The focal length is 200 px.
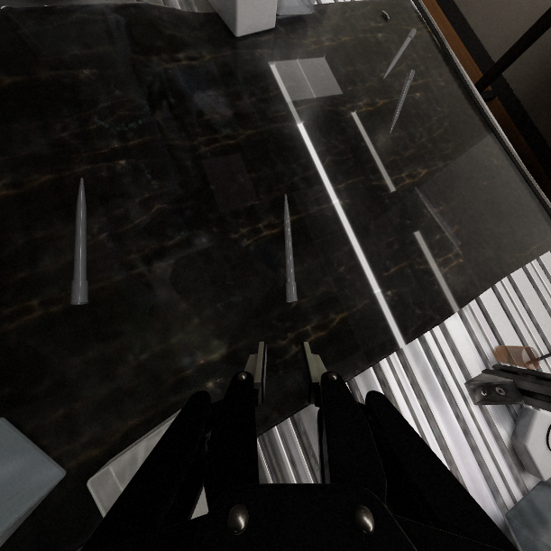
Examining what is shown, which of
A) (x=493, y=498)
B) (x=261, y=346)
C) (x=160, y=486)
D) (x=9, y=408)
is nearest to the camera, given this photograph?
(x=160, y=486)

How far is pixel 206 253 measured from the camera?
0.820 feet

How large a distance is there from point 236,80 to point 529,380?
56.4cm

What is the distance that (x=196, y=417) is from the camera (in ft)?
0.284

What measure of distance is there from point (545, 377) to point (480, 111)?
1.586ft

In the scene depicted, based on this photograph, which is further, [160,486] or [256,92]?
[256,92]

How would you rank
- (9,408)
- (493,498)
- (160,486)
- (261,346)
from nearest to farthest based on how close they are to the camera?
1. (160,486)
2. (261,346)
3. (9,408)
4. (493,498)

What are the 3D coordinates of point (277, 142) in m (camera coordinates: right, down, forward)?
(0.002, -0.199, 0.307)

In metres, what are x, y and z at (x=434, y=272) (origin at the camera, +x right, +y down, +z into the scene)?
(0.237, -0.003, 0.302)

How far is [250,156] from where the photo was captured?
29.3cm

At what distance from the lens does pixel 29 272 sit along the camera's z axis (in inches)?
8.38

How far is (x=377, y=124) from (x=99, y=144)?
16.50 inches

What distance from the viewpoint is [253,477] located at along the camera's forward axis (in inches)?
2.55

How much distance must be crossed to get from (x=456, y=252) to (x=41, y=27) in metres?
0.655

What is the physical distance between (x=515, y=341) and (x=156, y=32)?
0.699 m

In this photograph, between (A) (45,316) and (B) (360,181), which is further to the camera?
(B) (360,181)

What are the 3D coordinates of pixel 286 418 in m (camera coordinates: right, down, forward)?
(0.012, 0.162, 0.223)

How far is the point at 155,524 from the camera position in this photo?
57 mm

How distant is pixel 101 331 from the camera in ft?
0.695

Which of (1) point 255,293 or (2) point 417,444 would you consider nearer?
(2) point 417,444

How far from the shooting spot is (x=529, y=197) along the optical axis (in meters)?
0.377

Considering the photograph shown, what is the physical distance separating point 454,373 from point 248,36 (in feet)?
2.007

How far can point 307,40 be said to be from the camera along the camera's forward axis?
369 millimetres
